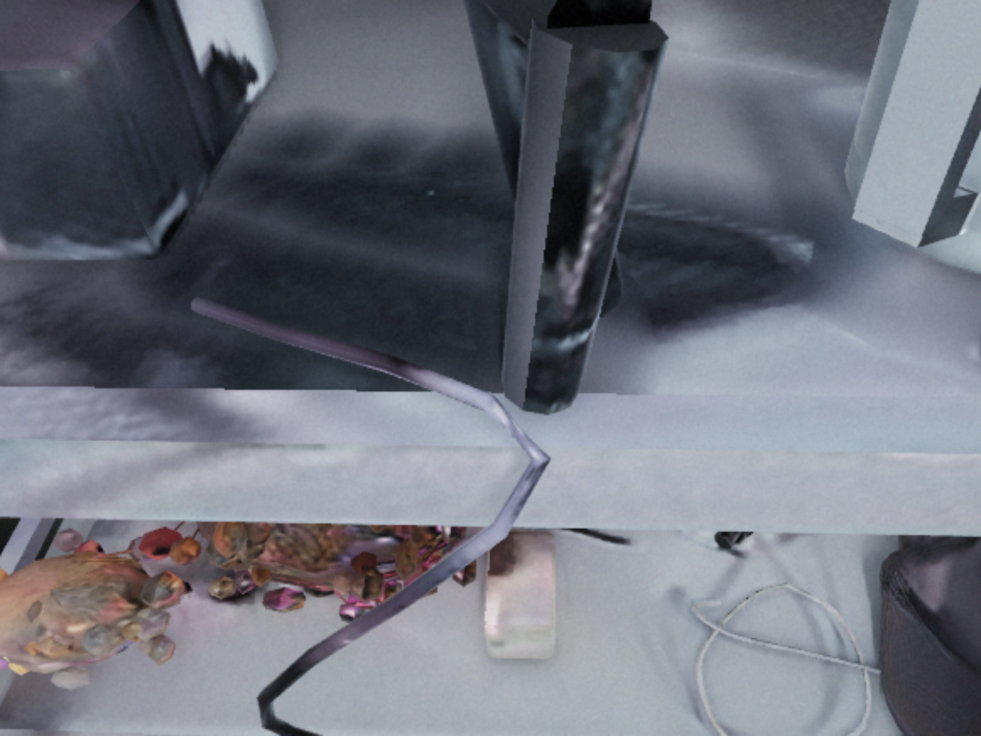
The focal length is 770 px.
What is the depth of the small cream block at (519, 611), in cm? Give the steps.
Real span ≈ 10.2 cm
Edge pixels: (519, 530), (519, 657)
Span in the image = 657 − 530 = 127 px
Depth = focal length × real span / span in the image = 770 × 10.2 / 127 = 61.8 cm
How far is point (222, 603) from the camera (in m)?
0.688
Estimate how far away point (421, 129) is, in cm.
46.3
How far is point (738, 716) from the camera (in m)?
0.615
